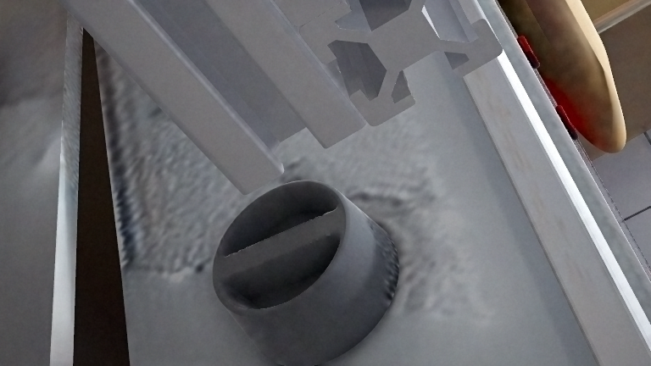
Relative to the camera, the stove knob at (292, 254) sits at a depth of 10 inches.
From the viewpoint of this photo, the spot at (402, 225) is 10 inches away.
For the spot at (299, 2) versus the spot at (416, 242), closer to the camera is the spot at (299, 2).
Going straight from the spot at (299, 2) to the stove knob at (292, 254) covers 5 inches.
Between the spot at (631, 342) and the spot at (63, 214), the one that lies farther from the camera is the spot at (63, 214).
